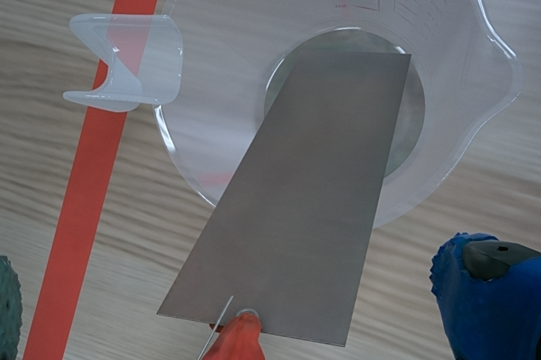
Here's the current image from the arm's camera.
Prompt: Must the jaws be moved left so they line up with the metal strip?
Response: No

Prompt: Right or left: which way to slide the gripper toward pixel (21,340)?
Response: Left

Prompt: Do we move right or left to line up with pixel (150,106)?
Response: Left

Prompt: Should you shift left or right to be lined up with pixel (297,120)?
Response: Right

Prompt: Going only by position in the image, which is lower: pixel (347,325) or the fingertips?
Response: Pixel (347,325)

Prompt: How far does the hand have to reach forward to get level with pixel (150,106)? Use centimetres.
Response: 16.0 cm

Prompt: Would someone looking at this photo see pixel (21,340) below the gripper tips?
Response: Yes

